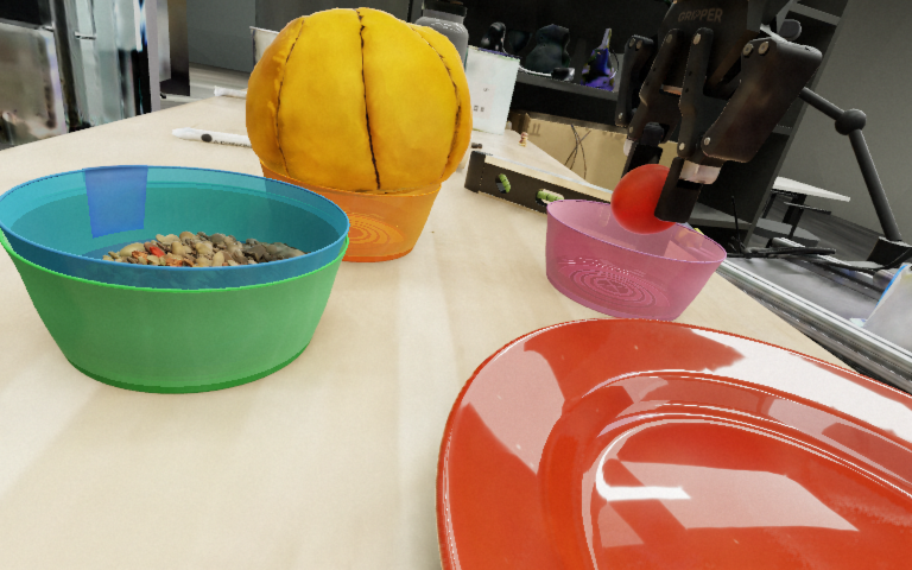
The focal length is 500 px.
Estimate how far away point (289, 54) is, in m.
0.259
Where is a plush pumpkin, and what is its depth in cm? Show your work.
Location: (302, 106)
Edges: (248, 83), (472, 116)
Apparent size = √((472 - 248)² + (116 - 83)²) = 226 px
Actual size ≈ 12.5 cm
Depth = focal length × actual size / apparent size = 500 × 12.5 / 226 = 27.7 cm
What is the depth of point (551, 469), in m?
0.161
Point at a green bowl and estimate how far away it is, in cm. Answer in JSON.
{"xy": [105, 342], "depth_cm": 16.0}
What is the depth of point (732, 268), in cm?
58.6
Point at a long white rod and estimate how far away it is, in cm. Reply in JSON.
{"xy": [198, 134], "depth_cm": 52.0}
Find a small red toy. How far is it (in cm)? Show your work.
Location: (635, 217)
Edges: (637, 167), (645, 234)
Apparent size = √((645 - 637)² + (234 - 167)²) = 67 px
Actual size ≈ 4.3 cm
Depth = focal length × actual size / apparent size = 500 × 4.3 / 67 = 32.1 cm
